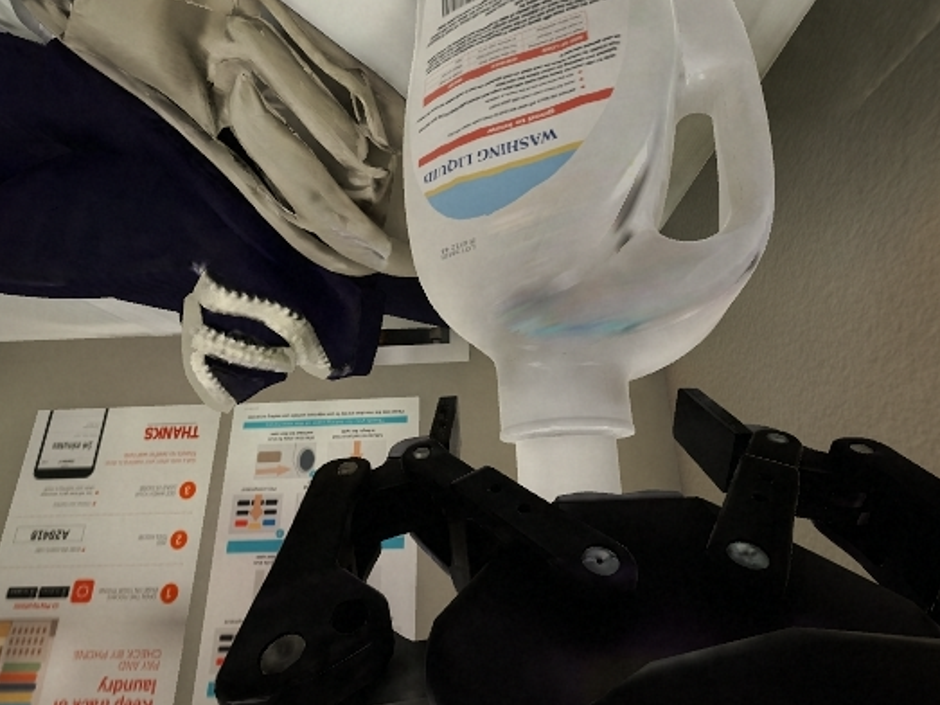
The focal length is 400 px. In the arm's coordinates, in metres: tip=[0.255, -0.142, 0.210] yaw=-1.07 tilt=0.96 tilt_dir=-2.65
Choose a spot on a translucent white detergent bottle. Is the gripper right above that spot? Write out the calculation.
Translucent white detergent bottle: pixel (513, 214)
Where the gripper would land: (533, 26)
Offset right in the image ≈ -0.018 m
Offset up in the image ≈ 0.018 m (measured in the arm's xy plane; from this camera angle, the point appears below the landing spot)
Image right, in the arm's axes = (cos(yaw), sin(yaw)) = (cos(-1.07), sin(-1.07)) = (0.480, -0.877)
Image up, in the arm's axes = (-sin(yaw), cos(yaw)) = (0.877, 0.480)
Move = offset right · image right + offset up · image up = -0.018 · (0.480, -0.877) + 0.018 · (0.877, 0.480) = (0.007, 0.024) m
Goal = tip + move = (0.255, -0.142) + (0.007, 0.024) = (0.262, -0.118) m
Length of the move = √(0.007² + 0.024²) = 0.025 m
Lined up (within 0.02 m)? 0.025 ≥ 0.02, so no
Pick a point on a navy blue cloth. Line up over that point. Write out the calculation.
Navy blue cloth: pixel (22, 204)
Where the gripper would land: (533, 26)
Offset right in the image ≈ -0.334 m
Offset up in the image ≈ -0.069 m
Image right, in the arm's axes = (cos(yaw), sin(yaw)) = (cos(-1.07), sin(-1.07)) = (0.480, -0.877)
Image up, in the arm's axes = (-sin(yaw), cos(yaw)) = (0.877, 0.480)
Move = offset right · image right + offset up · image up = -0.334 · (0.480, -0.877) + (-0.069) · (0.877, 0.480) = (-0.221, 0.260) m
Goal = tip + move = (0.255, -0.142) + (-0.221, 0.260) = (0.034, 0.118) m
Length of the move = √((-0.221)² + 0.260²) = 0.341 m
Already lined up (within 0.02 m)? 0.341 ≥ 0.02, so no
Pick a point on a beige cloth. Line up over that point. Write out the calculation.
Beige cloth: pixel (211, 60)
Where the gripper would land: (533, 26)
Offset right in the image ≈ -0.192 m
Offset up in the image ≈ -0.022 m
Image right, in the arm's axes = (cos(yaw), sin(yaw)) = (cos(-1.07), sin(-1.07)) = (0.480, -0.877)
Image up, in the arm's axes = (-sin(yaw), cos(yaw)) = (0.877, 0.480)
Move = offset right · image right + offset up · image up = -0.192 · (0.480, -0.877) + (-0.022) · (0.877, 0.480) = (-0.111, 0.158) m
Goal = tip + move = (0.255, -0.142) + (-0.111, 0.158) = (0.144, 0.016) m
Length of the move = √((-0.111)² + 0.158²) = 0.193 m
Already lined up (within 0.02 m)? 0.193 ≥ 0.02, so no
